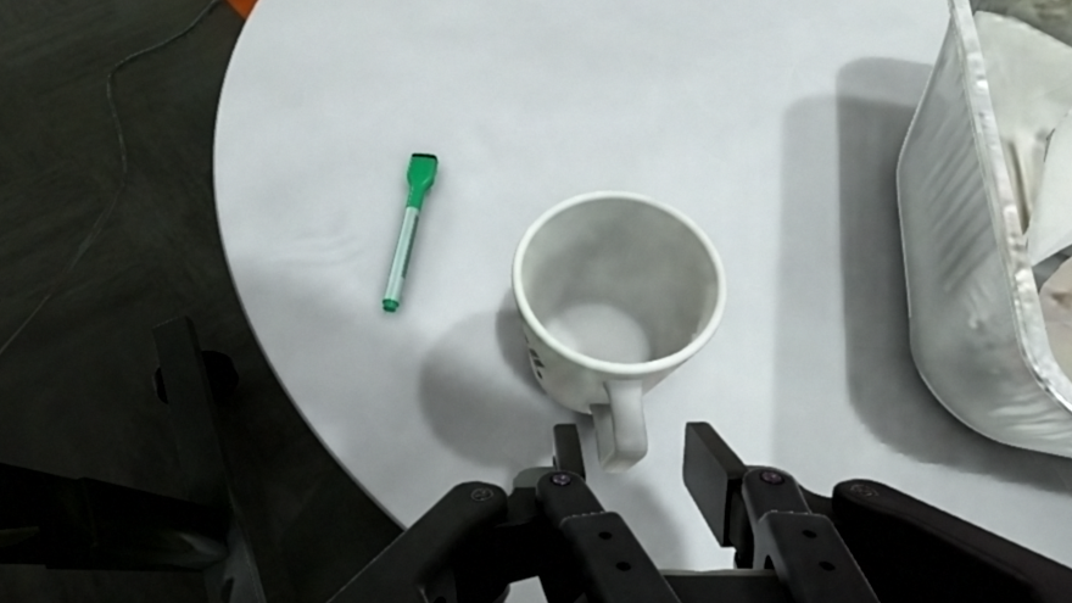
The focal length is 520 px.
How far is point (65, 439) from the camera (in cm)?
104.2
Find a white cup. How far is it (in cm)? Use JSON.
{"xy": [631, 317], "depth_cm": 31.1}
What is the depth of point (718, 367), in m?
0.31
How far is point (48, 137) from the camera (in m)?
1.37
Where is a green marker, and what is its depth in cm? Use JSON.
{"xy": [400, 277], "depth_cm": 32.1}
